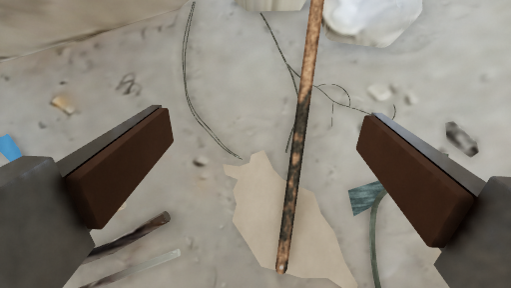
Input: Hey, is the long rusty metal strip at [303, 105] within 170 millimetres of your fingertips right now?
Output: yes
Input: What translation, sideways and vertical only, points the jaws at the torn beige paper at [253, 202]? Give it in mm.
Output: left by 10 and down by 124
Input: by how far is the long thin rods at [105, 282] above or below the gripper axis in the wrist cam image
Give it in mm.
Output: down by 170
Input: how far till the fingertips are even with the small grey fragment
Give it in mm. Digits only.
Output: 131
Input: What is the Euclidean distance from the gripper fingertips to the spot at pixel [255, 162]? Give it in mm. Digits only.
Output: 144
Input: Operator check: the long thin rods at [105, 282] left or right of TCP?
Output: left
